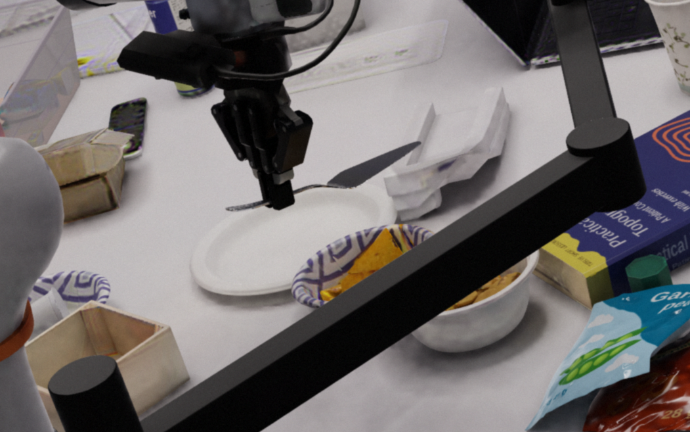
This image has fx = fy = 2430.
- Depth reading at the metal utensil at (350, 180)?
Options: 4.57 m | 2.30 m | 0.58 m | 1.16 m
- 2.30 m
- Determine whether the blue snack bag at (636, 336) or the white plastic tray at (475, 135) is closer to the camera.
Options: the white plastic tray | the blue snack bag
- the blue snack bag
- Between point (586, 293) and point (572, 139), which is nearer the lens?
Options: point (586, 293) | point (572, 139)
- point (572, 139)
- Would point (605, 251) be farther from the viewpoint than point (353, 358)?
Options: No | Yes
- Yes
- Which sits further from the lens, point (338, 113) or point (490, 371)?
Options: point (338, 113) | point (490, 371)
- point (338, 113)
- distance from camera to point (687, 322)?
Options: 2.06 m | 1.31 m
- 2.06 m
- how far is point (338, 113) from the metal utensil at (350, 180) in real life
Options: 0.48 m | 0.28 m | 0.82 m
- 0.48 m
